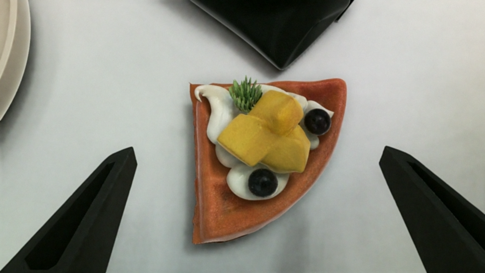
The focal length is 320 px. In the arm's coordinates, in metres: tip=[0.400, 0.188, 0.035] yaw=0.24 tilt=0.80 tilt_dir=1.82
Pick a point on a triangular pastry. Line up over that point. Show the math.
Triangular pastry: at (238, 194)
Where the gripper would land: (256, 165)
Error right in the picture ≈ -0.009 m
Error up in the picture ≈ -0.013 m
Picture right, in the arm's axes = (cos(yaw), sin(yaw)) = (cos(0.24), sin(0.24)) = (0.971, 0.238)
Picture up, in the arm's axes = (-sin(yaw), cos(yaw)) = (-0.238, 0.971)
Move = error right × picture right + error up × picture up = -0.009 × (0.971, 0.238) + (-0.013) × (-0.238, 0.971) = (-0.006, -0.015) m
Target = tip + move = (0.400, 0.188) + (-0.006, -0.015) = (0.394, 0.173) m
Length of the move = √((-0.006)² + (-0.015)²) = 0.016 m
Lined up already (within 0.02 m)? 0.016 < 0.02, so yes
